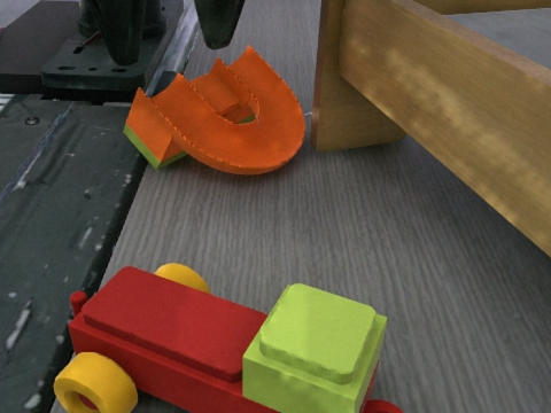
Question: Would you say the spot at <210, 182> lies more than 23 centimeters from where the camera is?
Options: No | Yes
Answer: Yes

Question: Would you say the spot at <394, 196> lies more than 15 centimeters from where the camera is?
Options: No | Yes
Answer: Yes

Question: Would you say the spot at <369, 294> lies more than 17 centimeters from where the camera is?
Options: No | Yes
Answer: Yes

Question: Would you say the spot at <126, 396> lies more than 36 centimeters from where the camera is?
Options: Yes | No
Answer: No

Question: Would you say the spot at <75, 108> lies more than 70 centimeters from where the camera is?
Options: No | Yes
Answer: No

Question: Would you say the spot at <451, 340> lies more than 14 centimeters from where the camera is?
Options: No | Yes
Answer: Yes

